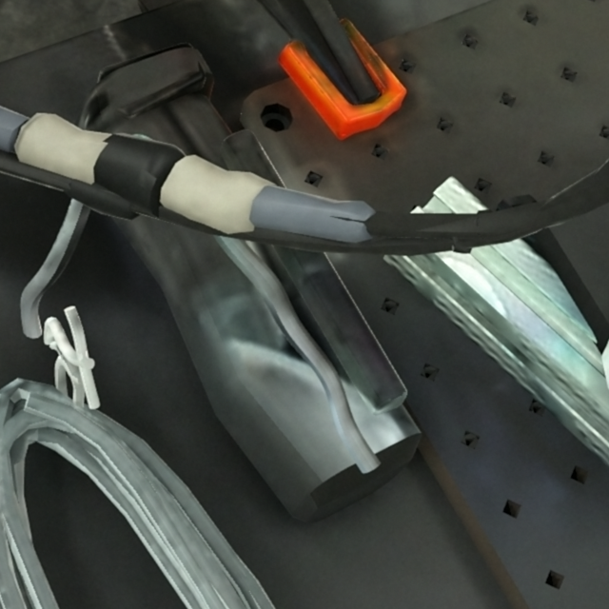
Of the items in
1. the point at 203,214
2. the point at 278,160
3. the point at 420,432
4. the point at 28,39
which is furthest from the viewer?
the point at 28,39

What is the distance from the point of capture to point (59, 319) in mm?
607

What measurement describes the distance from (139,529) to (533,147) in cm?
19.0

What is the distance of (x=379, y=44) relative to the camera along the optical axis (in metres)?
0.658

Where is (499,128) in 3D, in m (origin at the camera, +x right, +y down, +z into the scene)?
(0.065, -0.059, 0.651)

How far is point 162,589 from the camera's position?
1.890 ft

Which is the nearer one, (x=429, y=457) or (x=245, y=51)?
(x=429, y=457)

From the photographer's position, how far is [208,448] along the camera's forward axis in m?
0.598

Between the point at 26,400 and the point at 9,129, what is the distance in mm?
146

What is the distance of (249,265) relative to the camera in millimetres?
497

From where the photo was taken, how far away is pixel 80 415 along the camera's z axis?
1.834ft

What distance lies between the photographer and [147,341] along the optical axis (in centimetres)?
60.9

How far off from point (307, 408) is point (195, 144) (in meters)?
0.091

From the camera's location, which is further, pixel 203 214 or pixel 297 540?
pixel 297 540

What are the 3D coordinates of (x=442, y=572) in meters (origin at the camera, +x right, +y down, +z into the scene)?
(0.042, 0.082, 0.595)

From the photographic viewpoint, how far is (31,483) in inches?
22.93

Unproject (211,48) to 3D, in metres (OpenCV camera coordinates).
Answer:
(-0.031, -0.087, 0.660)

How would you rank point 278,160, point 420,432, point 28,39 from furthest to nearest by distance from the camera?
point 28,39 > point 278,160 > point 420,432

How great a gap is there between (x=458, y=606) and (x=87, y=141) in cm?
22.2

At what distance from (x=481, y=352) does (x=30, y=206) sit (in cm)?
15.1

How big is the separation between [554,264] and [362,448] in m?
0.123

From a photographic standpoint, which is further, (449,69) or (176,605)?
(449,69)

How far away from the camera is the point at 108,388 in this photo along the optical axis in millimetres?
600
